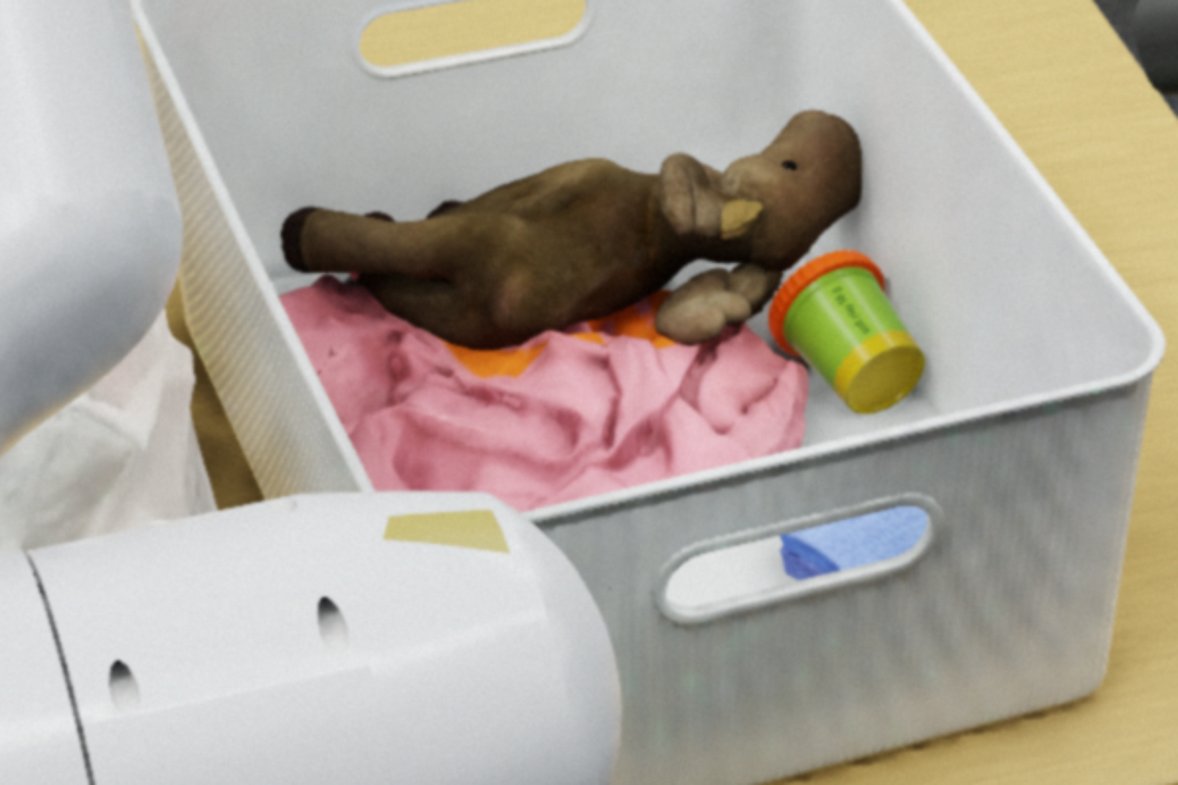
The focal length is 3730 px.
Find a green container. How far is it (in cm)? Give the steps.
Position in the image: (850, 305)
Opposite edges: (794, 272), (910, 389)
Size in the image = sqrt((910 - 794)^2 + (389 - 272)^2) = 165 px
Physical size ≈ 6.8 cm
Depth = focal length * physical size / size in the image = 3730 * 6.8 / 165 = 153.7 cm
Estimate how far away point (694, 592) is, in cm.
143.3
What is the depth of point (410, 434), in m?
1.469
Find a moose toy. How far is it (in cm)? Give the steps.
Position in the image: (564, 260)
Opposite edges: (375, 300), (853, 208)
Size in the image = sqrt((853 - 375)^2 + (300 - 208)^2) = 487 px
Physical size ≈ 20.0 cm
Depth = focal length * physical size / size in the image = 3730 * 20.0 / 487 = 153.2 cm
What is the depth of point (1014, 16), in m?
1.794
